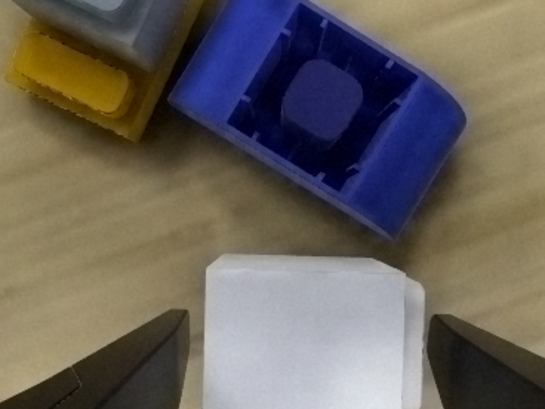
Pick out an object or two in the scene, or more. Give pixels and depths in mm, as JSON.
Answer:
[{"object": "blue toy brick", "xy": [271, 110], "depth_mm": 118}, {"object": "white toy block", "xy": [356, 360], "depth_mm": 91}]

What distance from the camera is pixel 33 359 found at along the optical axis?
124mm

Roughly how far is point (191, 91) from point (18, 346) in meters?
0.080

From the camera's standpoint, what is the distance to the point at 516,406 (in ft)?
0.246

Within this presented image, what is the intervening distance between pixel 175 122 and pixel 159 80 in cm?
1.1

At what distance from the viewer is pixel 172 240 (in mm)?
124

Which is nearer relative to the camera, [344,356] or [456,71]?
[344,356]

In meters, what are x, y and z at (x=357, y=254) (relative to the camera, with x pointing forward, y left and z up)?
(0.124, -0.022, -0.013)

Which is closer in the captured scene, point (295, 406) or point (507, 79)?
point (295, 406)

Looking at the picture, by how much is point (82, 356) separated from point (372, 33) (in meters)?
0.111

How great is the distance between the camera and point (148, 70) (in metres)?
0.112

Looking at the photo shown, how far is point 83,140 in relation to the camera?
12.5 cm

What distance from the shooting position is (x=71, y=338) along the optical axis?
0.124m

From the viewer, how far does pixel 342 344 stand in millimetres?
91

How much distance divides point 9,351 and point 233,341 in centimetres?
6.9

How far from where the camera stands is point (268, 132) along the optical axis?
11.8 cm

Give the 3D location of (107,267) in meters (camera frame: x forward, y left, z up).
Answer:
(0.124, 0.042, -0.017)
